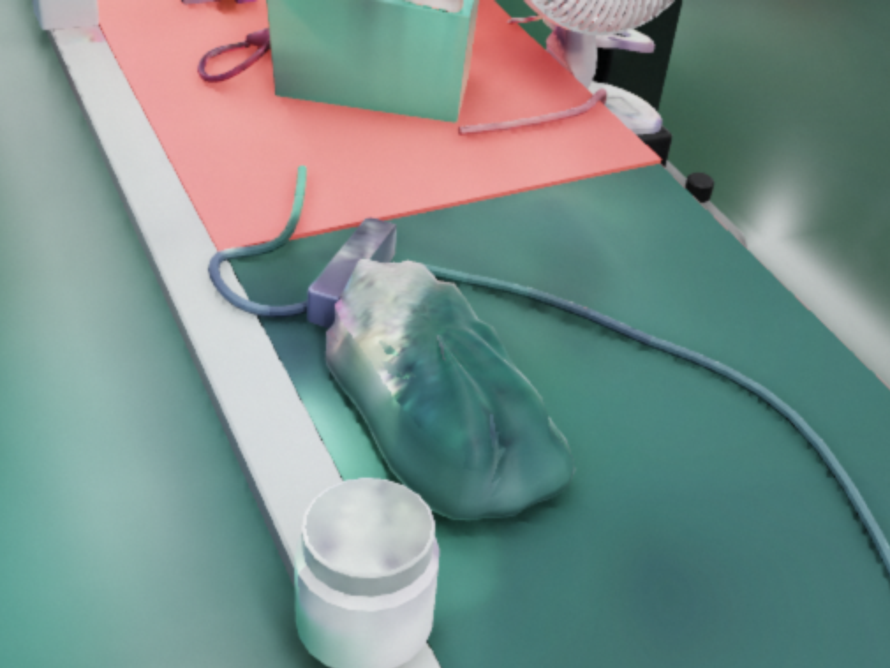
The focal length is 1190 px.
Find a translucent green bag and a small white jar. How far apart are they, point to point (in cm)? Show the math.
Translucent green bag: at (467, 406), depth ≈ 52.0 cm
Small white jar: at (342, 596), depth ≈ 43.8 cm
Difference in the image plane ≈ 8.0 cm
Depth difference = 52.0 - 43.8 = 8.2 cm
Straight-line distance = √(difference in the image plane² + depth difference²) = √(8.0² + 8.2²) = 11.5 cm
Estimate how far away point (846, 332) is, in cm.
184.5
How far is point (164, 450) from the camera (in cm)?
56.4
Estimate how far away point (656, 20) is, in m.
1.57
